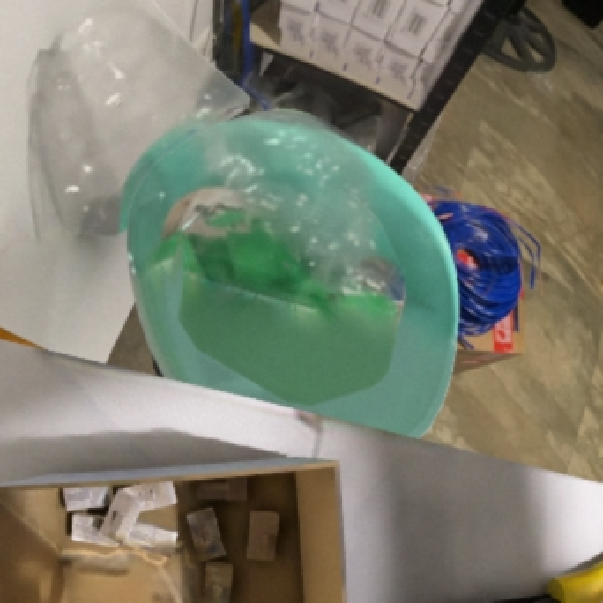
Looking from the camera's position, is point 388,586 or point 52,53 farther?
point 52,53

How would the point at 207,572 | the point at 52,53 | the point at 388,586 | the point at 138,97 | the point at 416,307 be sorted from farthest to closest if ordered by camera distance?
1. the point at 416,307
2. the point at 138,97
3. the point at 52,53
4. the point at 388,586
5. the point at 207,572

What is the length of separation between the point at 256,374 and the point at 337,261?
143 mm

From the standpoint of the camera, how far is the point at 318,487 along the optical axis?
16.3cm

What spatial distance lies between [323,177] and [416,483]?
0.36 metres

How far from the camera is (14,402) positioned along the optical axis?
0.653ft

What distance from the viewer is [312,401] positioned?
1.629 ft

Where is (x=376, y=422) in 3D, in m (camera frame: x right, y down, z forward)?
(0.088, 0.137, 0.552)

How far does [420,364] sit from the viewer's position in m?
0.54

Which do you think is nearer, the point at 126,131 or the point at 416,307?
the point at 126,131

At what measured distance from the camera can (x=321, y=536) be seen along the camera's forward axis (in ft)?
0.52

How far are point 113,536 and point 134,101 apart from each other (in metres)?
0.47

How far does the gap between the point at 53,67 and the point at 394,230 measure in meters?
0.41

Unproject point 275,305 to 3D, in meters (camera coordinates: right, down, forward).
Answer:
(-0.026, 0.005, 0.506)

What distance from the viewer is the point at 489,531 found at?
22.3 cm

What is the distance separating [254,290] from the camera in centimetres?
51.1

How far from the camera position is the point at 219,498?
195 mm
